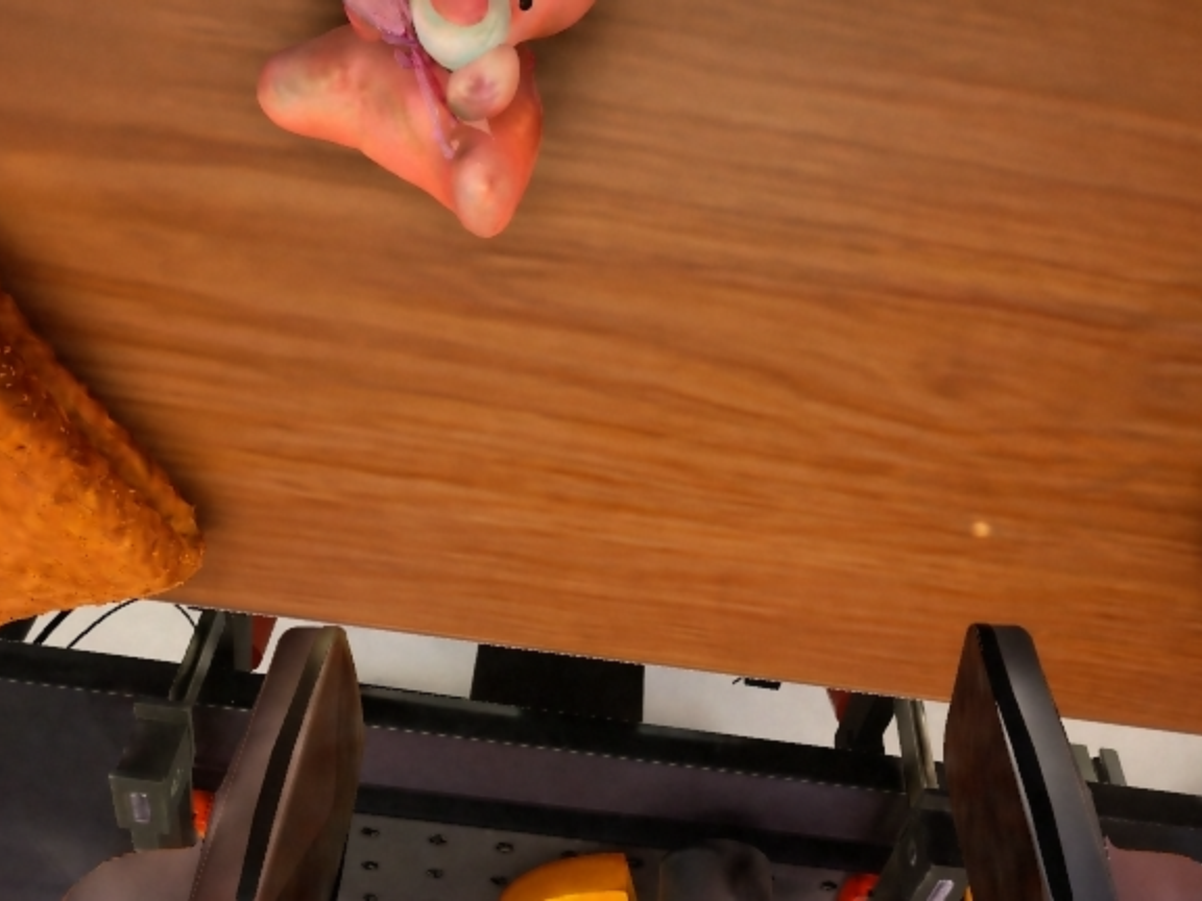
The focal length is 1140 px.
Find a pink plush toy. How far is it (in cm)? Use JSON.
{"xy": [470, 82], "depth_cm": 19.2}
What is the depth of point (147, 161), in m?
0.242
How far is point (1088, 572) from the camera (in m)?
0.314
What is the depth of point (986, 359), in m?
0.269
